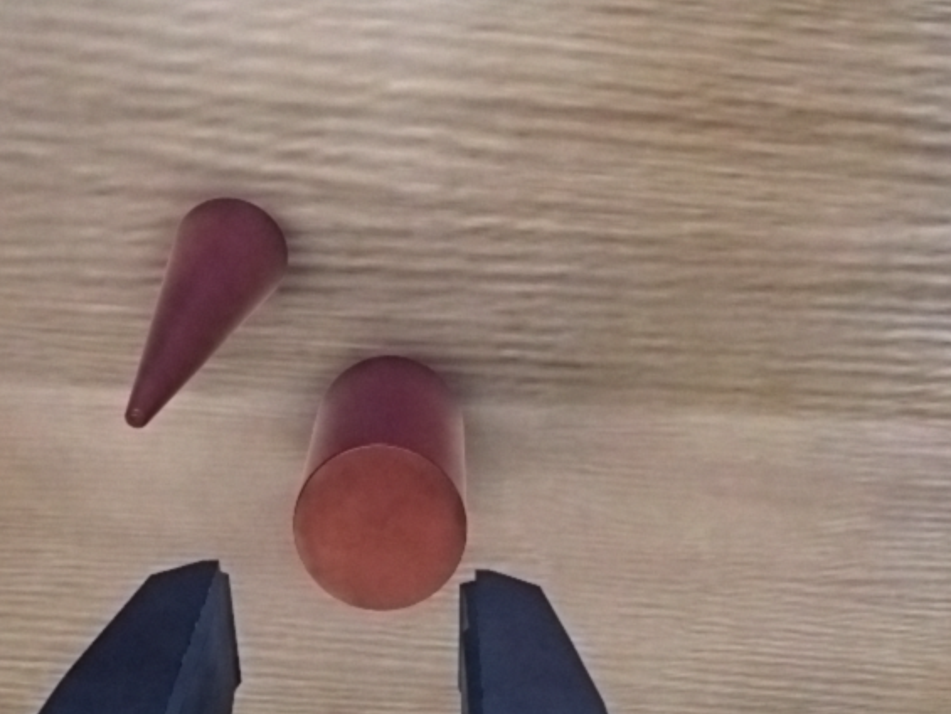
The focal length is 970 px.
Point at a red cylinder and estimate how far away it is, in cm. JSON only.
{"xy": [367, 507], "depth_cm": 19.5}
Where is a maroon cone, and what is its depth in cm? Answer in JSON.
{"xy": [234, 241], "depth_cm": 19.3}
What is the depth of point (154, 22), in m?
0.192
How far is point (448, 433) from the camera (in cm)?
20.7
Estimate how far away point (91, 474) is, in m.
0.239
